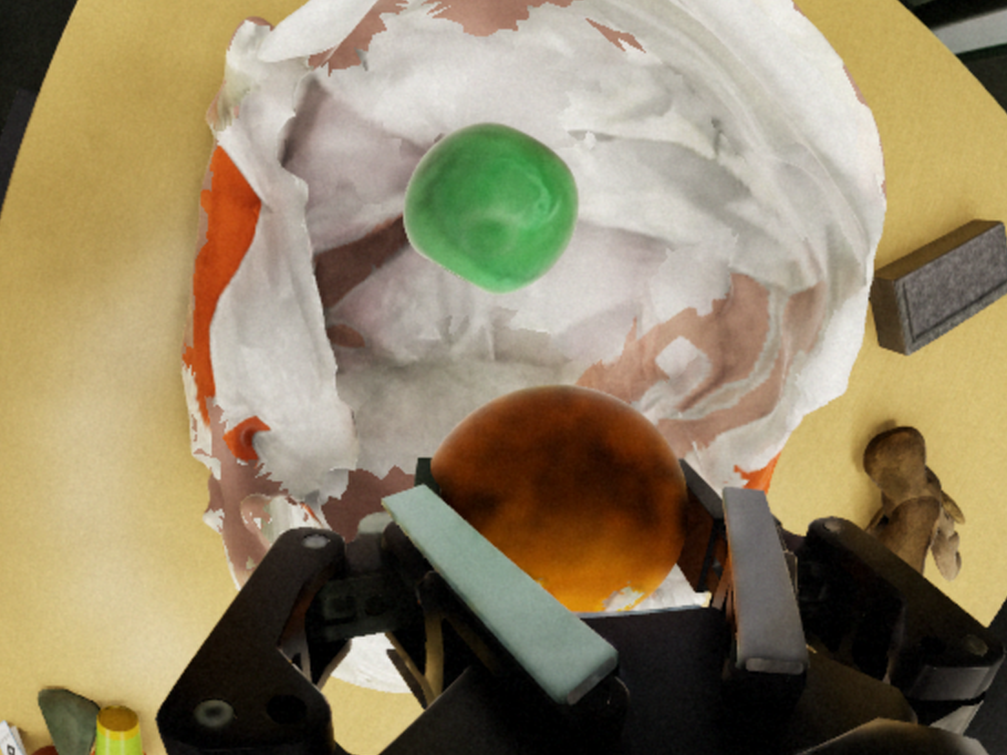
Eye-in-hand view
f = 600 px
| true width of the green toy fruit seen at 493,183 | 72mm |
| the dark grey block seen at 947,263 distance from lens | 268mm |
| more remote of the brown toy seen at 934,515 and the green toy fruit seen at 493,183 | the brown toy |
| the brown toy seen at 934,515 / the dark grey block seen at 947,263 distance | 162mm |
